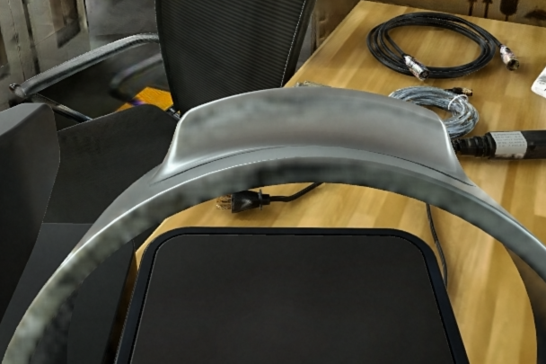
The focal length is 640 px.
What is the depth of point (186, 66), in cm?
140.1
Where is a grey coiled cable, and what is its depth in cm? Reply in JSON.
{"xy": [421, 92], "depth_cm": 100.8}
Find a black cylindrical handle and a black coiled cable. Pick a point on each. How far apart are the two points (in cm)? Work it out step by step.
Black cylindrical handle: at (509, 146), depth ≈ 85.3 cm
Black coiled cable: at (440, 22), depth ≈ 126.3 cm
Offset in the image plane ≈ 21.9 cm
Depth offset = 126.3 − 85.3 = 41.0 cm
Distance = √(offset in the image plane² + depth offset²) = √(21.9² + 41.0²) = 46.5 cm
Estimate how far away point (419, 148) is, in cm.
12.2
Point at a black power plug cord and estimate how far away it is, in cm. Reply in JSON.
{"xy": [254, 201], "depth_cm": 76.0}
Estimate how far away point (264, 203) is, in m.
0.765
